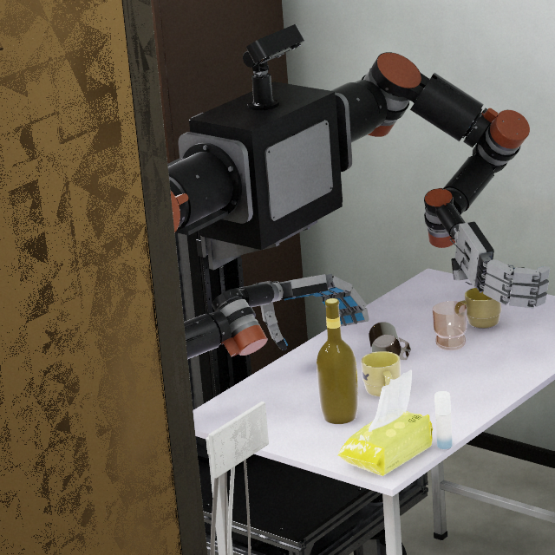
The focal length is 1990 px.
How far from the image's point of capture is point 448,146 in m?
5.29

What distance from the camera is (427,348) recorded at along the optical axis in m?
4.56

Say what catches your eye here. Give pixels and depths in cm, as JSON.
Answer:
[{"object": "pink glass cup", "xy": [445, 315], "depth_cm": 448.9}, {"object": "transparent grey mug", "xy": [382, 330], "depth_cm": 450.1}, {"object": "white bottle", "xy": [441, 442], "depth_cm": 409.1}, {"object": "yellow-green tissue pack", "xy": [385, 440], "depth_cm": 400.2}, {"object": "olive green glass bottle", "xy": [343, 366], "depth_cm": 418.0}]

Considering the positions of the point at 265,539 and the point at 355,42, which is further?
the point at 355,42

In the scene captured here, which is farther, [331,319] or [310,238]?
[310,238]

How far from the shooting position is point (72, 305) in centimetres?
311.0

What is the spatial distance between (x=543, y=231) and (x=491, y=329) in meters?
0.66

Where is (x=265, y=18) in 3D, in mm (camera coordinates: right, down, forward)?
(-31, -690, 5307)

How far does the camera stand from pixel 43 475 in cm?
313.8

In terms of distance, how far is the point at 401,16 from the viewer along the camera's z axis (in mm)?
5219

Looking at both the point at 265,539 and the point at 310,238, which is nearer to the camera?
the point at 265,539

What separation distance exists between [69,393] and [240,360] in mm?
1755

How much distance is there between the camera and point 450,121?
4.74 m

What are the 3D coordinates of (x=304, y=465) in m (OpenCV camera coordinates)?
(0.056, 0.386, 4.090)

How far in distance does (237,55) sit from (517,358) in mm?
1263

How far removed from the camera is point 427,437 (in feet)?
13.40

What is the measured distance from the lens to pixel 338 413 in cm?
421.9

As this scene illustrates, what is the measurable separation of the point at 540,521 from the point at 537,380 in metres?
0.96
